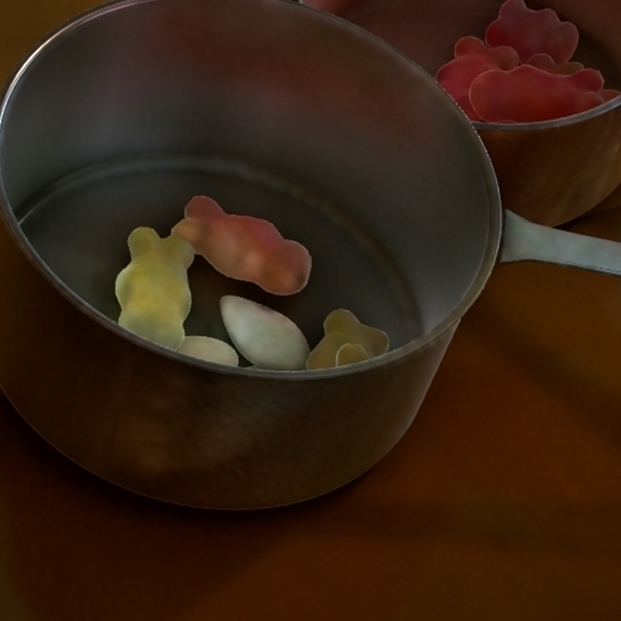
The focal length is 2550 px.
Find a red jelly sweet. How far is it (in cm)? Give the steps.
Pixel: (287, 273)
Edge pixels: (180, 222), (309, 273)
Size in pixels = √((309 − 180)² + (273 − 222)²) = 139 px
Actual size ≈ 2.4 cm
Distance from the camera = focal length × actual size / size in pixels = 2550 × 2.4 / 139 = 44.0 cm
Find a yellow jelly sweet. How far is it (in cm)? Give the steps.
Pixel: (153, 280)
Edge pixels: (116, 279), (190, 295)
Size in pixels = √((190 − 116)² + (295 − 279)²) = 76 px
Actual size ≈ 1.3 cm
Distance from the camera = focal length × actual size / size in pixels = 2550 × 1.3 / 76 = 43.6 cm
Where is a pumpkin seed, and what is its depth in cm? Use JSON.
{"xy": [277, 333], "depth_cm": 44.0}
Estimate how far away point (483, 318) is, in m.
0.458
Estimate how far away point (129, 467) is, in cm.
41.1
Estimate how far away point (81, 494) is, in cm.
42.5
